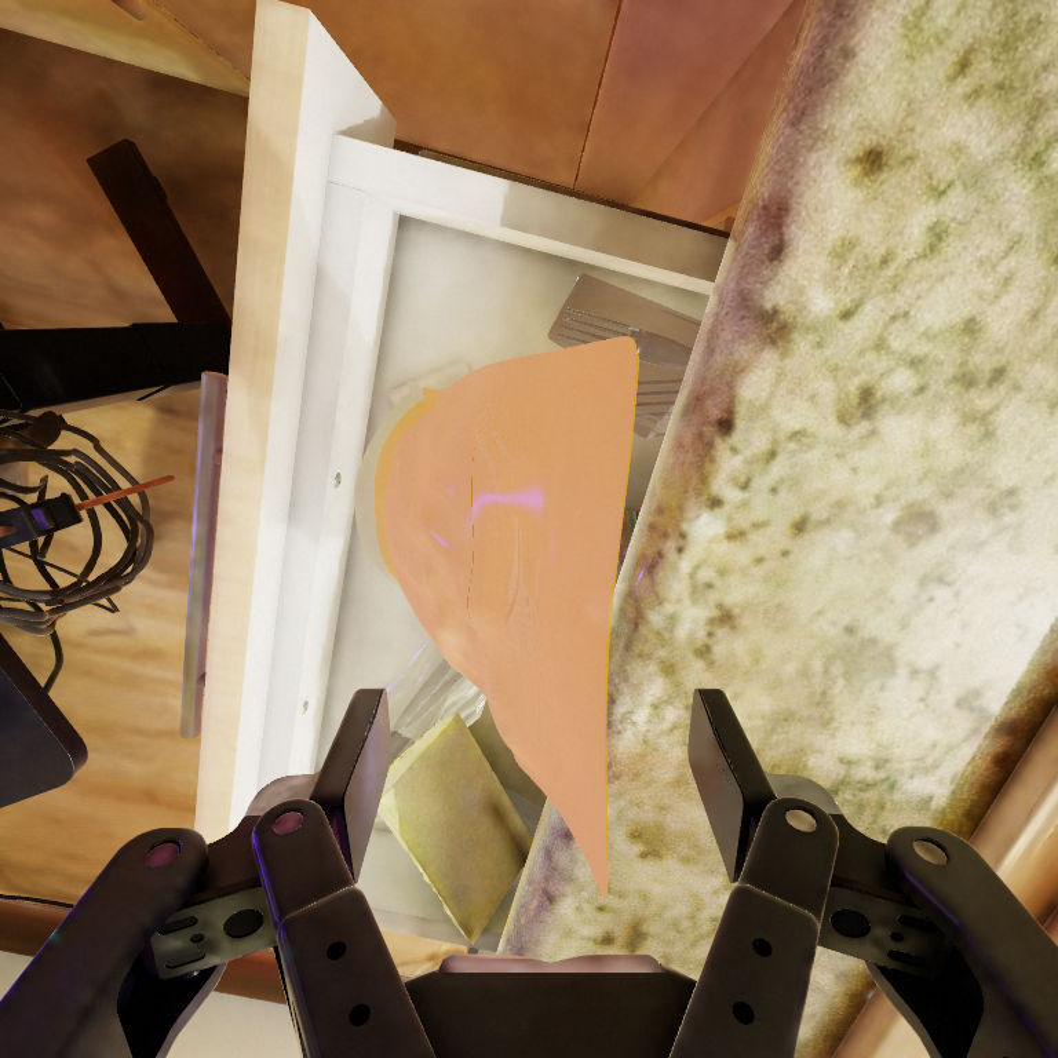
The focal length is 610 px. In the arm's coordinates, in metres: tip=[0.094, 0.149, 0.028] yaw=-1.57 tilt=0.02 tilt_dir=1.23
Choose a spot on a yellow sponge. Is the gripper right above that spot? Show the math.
Yellow sponge: at (431, 794)
Spot straight below the gripper: (539, 657)
Offset right in the image ≈ -0.061 m
Offset up in the image ≈ -0.160 m
Image right, in the arm's axes = (cos(yaw), sin(yaw)) = (cos(-1.57), sin(-1.57)) = (0.001, -1.000)
Image up, in the arm's axes = (-sin(yaw), cos(yaw)) = (1.000, 0.001)
Move = offset right × image right + offset up × image up = -0.061 × (0.001, -1.000) + (-0.160) × (1.000, 0.001) = (-0.160, 0.061) m
Target = tip + move = (0.094, 0.149) + (-0.160, 0.061) = (-0.066, 0.210) m
Distance to move = √((-0.160)² + 0.061²) = 0.171 m
Lined up (within 0.02 m)? 0.171 ≥ 0.02, so no
